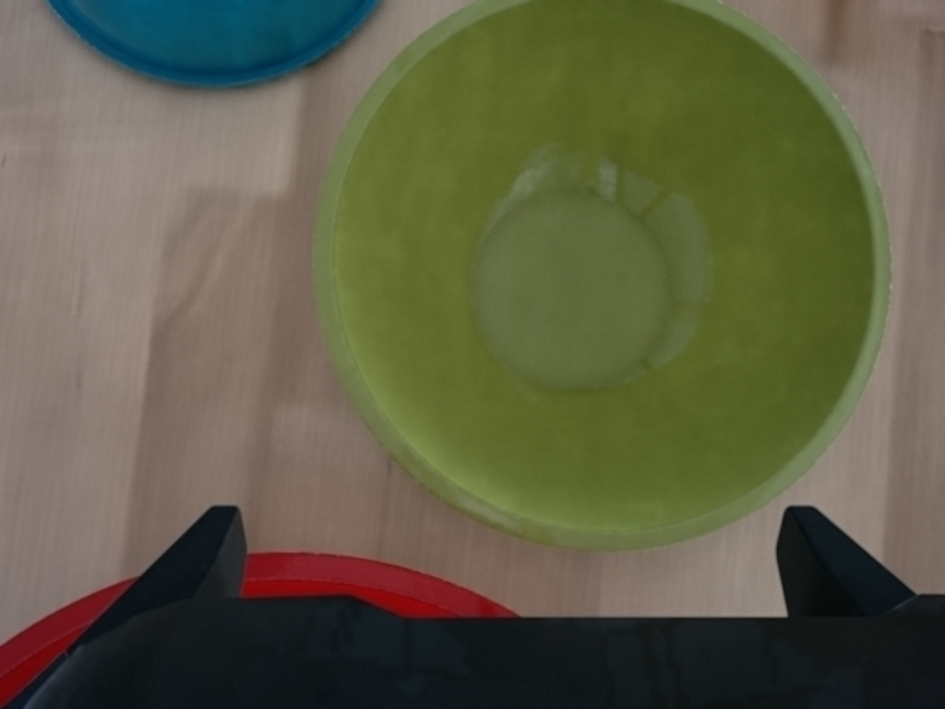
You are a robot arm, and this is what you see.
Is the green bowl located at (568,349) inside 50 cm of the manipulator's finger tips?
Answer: Yes
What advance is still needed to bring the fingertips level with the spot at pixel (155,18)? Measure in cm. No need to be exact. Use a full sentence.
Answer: Looking down the gripper's axis, the fingertips are behind the spot at pixel (155,18) by 26 cm.
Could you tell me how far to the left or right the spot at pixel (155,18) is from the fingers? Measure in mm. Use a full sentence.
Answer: Relative to the jaws, the side-to-side position of the spot at pixel (155,18) is 123 mm left.
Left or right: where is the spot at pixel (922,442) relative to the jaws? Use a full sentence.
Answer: To bring the tool in line with the spot at pixel (922,442), nudge it right.
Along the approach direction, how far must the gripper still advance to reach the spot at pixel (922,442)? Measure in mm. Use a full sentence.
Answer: The along-axis distance from the fingertips to the spot at pixel (922,442) works out to 201 mm.
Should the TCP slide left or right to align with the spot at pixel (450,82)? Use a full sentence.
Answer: With respect to the fingers, the spot at pixel (450,82) is located on the left.
